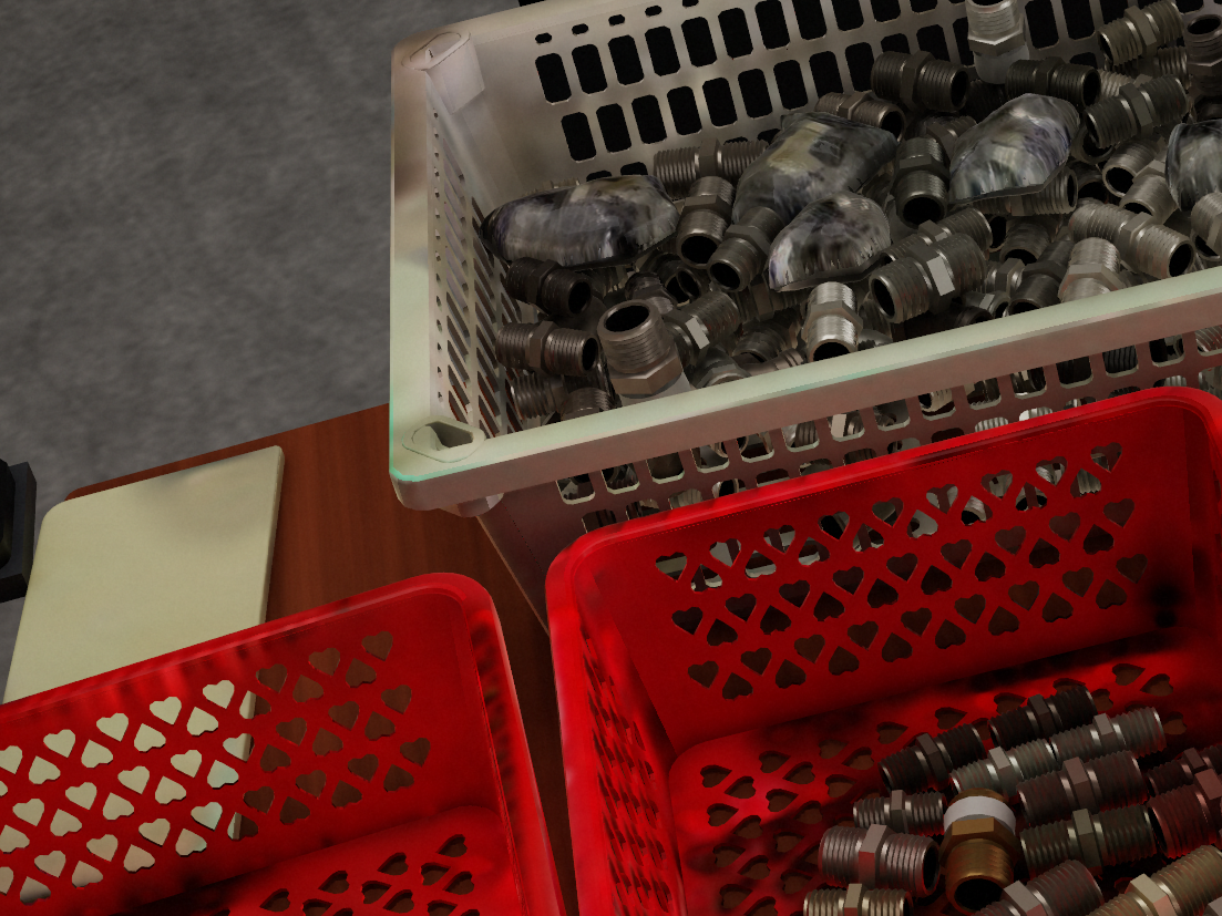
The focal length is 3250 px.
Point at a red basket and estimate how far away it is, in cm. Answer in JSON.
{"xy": [475, 719], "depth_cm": 115.5}
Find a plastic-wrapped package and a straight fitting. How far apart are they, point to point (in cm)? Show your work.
Plastic-wrapped package: pixel (618, 227), depth ≈ 133.8 cm
Straight fitting: pixel (1166, 93), depth ≈ 132.5 cm
Offset in the image plane ≈ 23.0 cm
Depth offset = 133.8 − 132.5 = 1.3 cm
Total distance = √(offset in the image plane² + depth offset²) = √(23.0² + 1.3²) = 23.0 cm
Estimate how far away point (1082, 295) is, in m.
1.215
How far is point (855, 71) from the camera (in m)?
1.679
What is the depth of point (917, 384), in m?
1.129
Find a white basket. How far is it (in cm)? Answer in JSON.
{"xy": [481, 474], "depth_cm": 114.2}
